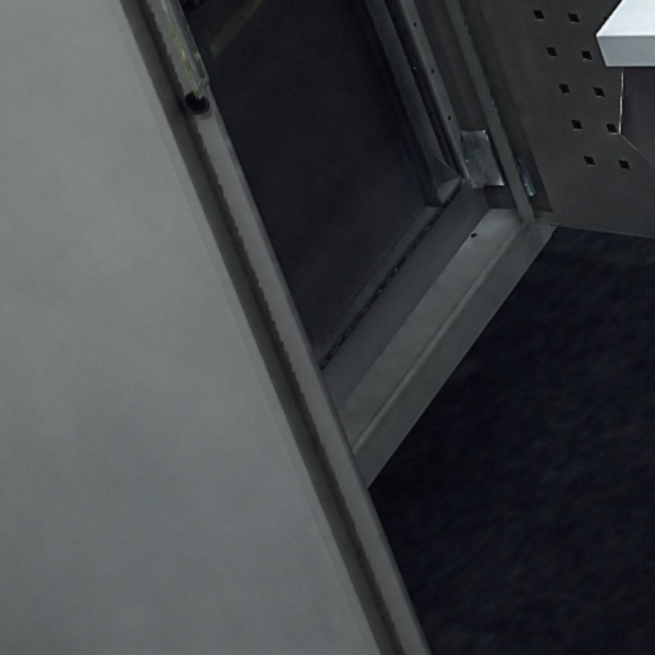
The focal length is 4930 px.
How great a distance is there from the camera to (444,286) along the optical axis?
4.371 m

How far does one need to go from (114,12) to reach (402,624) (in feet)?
1.568

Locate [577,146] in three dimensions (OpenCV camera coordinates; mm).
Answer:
(219, -158, 4309)

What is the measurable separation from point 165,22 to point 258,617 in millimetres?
434

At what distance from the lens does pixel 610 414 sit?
165.24 inches

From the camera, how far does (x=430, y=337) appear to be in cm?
430.8

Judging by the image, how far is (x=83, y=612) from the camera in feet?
10.356

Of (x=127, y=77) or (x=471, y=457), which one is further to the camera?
(x=471, y=457)

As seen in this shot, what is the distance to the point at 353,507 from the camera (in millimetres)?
3063

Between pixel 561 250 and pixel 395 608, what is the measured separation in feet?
4.501

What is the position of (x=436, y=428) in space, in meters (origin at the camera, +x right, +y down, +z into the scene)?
(0.094, 0.087, 4.267)

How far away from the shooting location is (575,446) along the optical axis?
4174 millimetres

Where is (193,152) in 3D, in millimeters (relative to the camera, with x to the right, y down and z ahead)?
(-80, -104, 2925)

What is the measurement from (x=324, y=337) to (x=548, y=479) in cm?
24.6

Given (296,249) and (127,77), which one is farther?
(296,249)

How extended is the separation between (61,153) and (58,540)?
30.5cm

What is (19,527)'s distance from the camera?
312.8 cm

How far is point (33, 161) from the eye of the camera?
294.5 cm

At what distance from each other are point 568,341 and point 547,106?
0.206m

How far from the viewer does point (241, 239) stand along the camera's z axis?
2.960 metres
